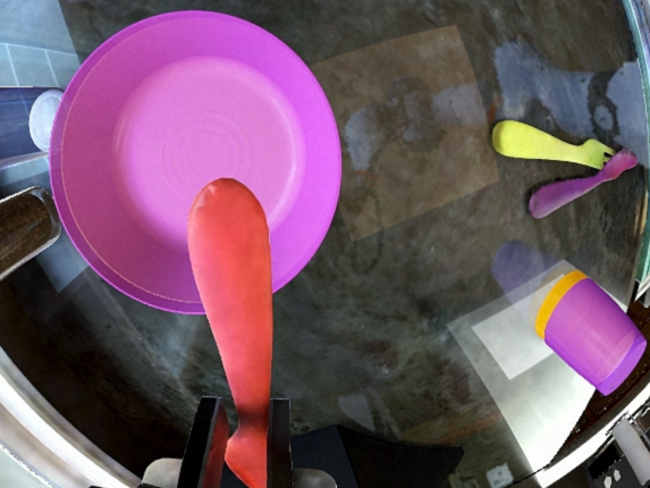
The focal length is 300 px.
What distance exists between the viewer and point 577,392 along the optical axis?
335 millimetres

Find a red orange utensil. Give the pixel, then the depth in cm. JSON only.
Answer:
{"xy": [227, 286], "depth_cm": 6.7}

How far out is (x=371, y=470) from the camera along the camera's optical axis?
0.819ft

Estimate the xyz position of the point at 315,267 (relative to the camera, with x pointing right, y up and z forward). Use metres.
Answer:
(-0.005, -0.014, 0.179)

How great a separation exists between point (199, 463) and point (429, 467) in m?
0.36

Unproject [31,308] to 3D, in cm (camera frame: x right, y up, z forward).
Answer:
(-24.7, -5.7, 16.5)

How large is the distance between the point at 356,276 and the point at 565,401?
1.528 feet

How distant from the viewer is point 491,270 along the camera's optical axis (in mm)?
199

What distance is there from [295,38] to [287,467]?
0.18m

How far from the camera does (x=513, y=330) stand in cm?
23.1

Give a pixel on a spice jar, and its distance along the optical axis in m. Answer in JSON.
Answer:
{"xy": [13, 136], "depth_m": 0.075}

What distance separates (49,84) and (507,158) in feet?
0.96

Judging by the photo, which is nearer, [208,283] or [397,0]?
[208,283]

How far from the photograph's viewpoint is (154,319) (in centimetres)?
18.1

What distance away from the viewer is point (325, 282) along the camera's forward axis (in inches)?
7.24

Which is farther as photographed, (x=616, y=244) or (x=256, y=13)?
(x=616, y=244)

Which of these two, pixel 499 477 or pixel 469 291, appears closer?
pixel 469 291

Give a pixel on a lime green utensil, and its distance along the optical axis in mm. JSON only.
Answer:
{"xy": [515, 145], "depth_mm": 159}

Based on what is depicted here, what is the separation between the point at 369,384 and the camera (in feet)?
0.75

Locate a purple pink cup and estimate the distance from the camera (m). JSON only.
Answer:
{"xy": [577, 321], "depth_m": 0.183}

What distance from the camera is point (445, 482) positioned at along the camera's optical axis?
380 mm
